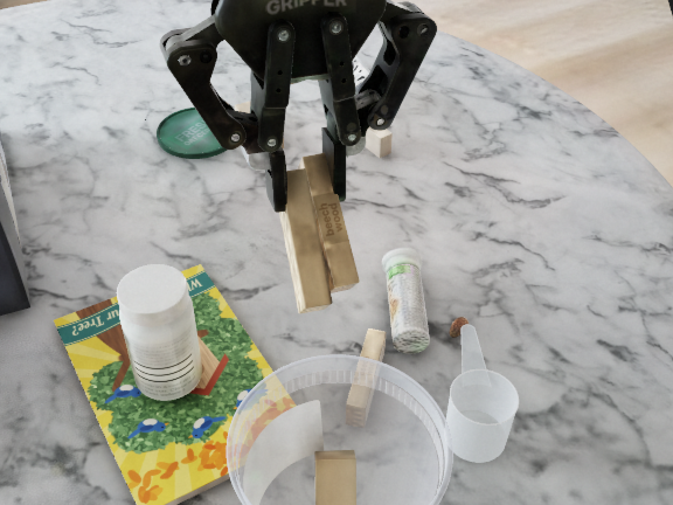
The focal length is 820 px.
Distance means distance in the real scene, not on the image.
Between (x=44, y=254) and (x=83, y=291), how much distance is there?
6.3 cm

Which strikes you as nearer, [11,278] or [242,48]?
[242,48]

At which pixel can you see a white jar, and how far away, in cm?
(166, 368), 57.0 cm

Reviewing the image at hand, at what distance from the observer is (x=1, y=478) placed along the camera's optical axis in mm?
559

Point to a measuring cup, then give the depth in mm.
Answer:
(478,392), 591 mm

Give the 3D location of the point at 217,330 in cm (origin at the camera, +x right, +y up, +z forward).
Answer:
(-9.4, -6.1, 64.8)

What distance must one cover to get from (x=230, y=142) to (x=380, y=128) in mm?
78

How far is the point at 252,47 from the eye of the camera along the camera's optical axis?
0.384 meters

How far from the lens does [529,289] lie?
27.52 inches

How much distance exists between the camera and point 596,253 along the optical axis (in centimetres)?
73.3

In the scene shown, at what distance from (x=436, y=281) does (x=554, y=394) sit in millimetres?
141

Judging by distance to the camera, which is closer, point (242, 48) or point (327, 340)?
point (242, 48)

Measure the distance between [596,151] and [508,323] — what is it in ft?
0.875

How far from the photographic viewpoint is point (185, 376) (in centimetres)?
58.5

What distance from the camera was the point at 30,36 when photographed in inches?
39.07

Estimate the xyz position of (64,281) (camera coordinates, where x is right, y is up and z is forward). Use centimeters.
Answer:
(-23.2, -2.4, 69.6)

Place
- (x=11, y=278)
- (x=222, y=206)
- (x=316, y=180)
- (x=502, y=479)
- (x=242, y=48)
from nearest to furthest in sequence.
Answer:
(x=242, y=48) → (x=316, y=180) → (x=502, y=479) → (x=11, y=278) → (x=222, y=206)

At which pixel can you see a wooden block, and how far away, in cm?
(338, 491), 49.5 cm

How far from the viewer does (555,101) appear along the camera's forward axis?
90.9 cm

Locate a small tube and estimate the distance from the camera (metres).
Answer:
[406,311], 0.638 metres

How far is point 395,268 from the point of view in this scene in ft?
2.209
